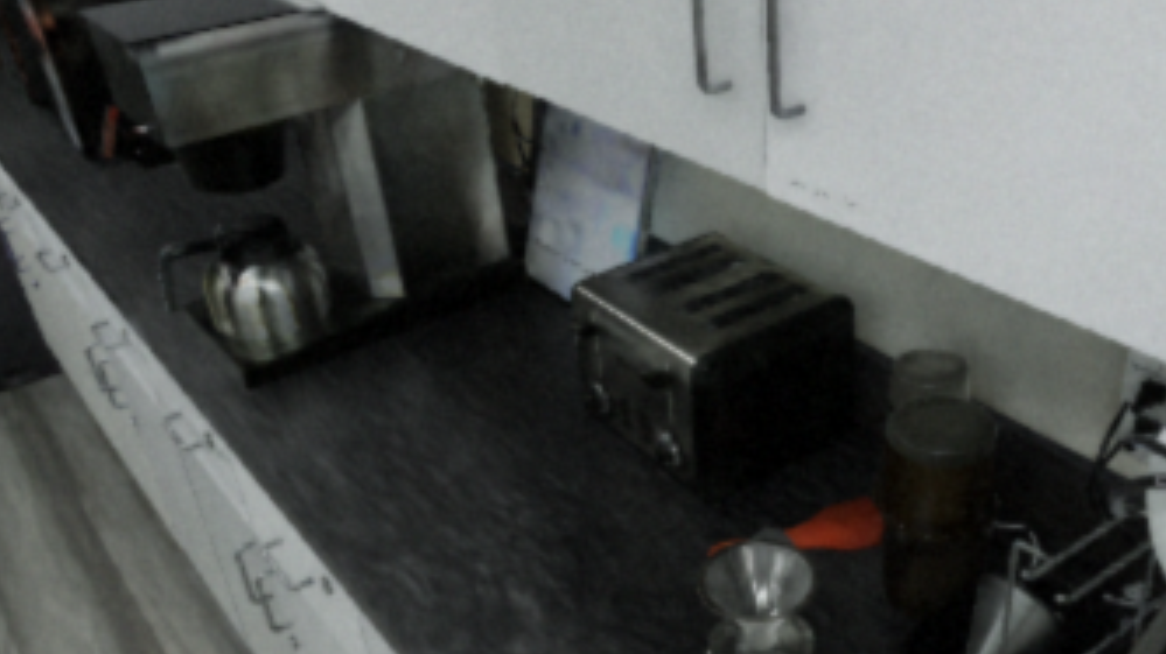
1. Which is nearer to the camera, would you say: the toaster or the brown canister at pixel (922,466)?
the brown canister
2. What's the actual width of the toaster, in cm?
34.7 centimetres
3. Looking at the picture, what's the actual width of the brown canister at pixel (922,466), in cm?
10.0 centimetres
